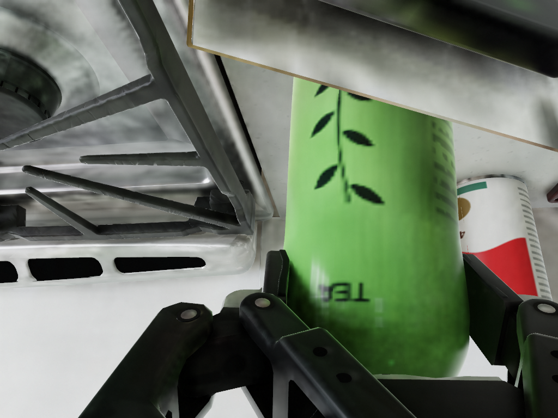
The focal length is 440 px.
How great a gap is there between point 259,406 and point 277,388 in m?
0.017

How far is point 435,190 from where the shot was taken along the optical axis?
0.481 feet

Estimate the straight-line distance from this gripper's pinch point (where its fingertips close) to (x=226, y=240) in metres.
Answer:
0.234

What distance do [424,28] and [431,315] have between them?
8.6cm

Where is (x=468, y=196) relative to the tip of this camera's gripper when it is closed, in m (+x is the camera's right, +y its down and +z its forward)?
(0.126, -0.034, 0.200)

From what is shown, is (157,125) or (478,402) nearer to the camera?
(478,402)

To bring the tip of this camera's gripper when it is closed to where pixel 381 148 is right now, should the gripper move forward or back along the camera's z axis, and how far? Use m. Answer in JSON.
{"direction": "back", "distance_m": 0.023}

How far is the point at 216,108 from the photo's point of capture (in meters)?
0.278

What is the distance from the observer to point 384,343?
0.408ft

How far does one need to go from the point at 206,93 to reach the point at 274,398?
202 millimetres

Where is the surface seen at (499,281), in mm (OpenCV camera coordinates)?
(69, 23, 139)

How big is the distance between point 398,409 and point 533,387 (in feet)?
0.093

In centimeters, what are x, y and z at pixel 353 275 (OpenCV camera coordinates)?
(2.2, 2.0, 13.1)

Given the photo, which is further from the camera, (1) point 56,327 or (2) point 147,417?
(1) point 56,327

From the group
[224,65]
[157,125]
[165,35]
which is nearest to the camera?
[165,35]

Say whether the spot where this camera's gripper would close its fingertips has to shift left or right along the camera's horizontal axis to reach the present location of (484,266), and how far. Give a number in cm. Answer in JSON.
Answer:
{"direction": "right", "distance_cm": 3.6}

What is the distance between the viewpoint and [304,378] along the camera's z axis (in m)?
0.086

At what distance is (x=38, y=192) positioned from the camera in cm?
32.1

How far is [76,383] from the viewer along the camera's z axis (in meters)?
0.442

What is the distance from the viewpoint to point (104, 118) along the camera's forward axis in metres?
0.355

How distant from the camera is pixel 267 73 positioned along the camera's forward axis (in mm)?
262

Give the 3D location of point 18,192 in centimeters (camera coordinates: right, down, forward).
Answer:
(-24.2, -1.5, 41.2)

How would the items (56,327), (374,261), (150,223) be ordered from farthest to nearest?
(56,327) > (150,223) > (374,261)

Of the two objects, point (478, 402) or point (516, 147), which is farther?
point (516, 147)

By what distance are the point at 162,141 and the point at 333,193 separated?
272 mm

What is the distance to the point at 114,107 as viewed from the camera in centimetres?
22.1

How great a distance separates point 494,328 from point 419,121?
0.233ft
